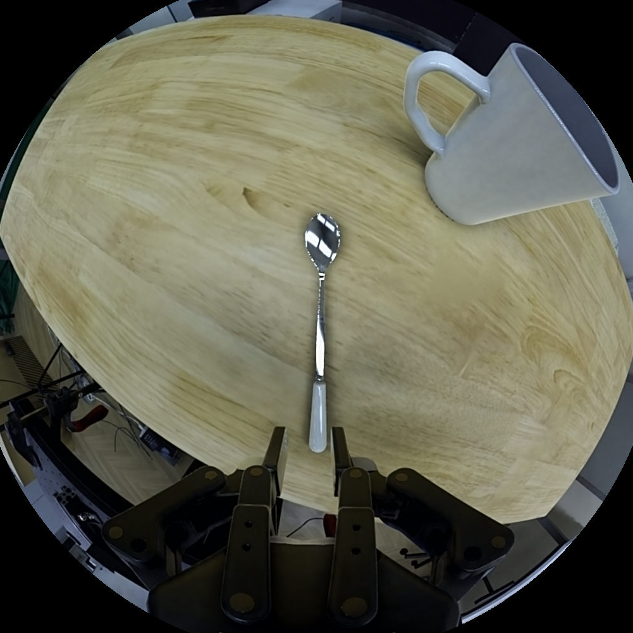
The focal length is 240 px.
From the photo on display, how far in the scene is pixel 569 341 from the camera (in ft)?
0.547

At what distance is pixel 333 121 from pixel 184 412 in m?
0.278

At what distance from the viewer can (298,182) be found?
15.3 cm

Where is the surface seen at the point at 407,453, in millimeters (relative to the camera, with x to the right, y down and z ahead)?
(82, 124, 178)

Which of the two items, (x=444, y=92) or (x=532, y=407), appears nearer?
(x=444, y=92)

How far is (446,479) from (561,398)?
196 millimetres

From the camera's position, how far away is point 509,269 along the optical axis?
159 millimetres

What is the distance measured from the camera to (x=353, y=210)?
0.511 ft

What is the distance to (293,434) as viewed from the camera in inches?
6.91

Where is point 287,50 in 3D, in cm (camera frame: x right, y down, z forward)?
(-3.1, -28.2, 13.3)

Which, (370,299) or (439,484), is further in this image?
(439,484)

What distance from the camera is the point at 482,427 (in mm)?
176

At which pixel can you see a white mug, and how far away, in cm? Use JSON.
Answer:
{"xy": [485, 165], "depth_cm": 8.2}

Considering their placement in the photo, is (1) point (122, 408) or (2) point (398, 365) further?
(1) point (122, 408)

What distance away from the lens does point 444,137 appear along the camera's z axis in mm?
108

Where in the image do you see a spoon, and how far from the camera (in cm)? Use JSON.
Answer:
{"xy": [321, 255], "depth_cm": 15.8}

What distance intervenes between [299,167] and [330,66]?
0.135 m

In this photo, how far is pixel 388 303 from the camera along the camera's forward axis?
0.163 meters

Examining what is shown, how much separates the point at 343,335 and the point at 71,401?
1.393 feet
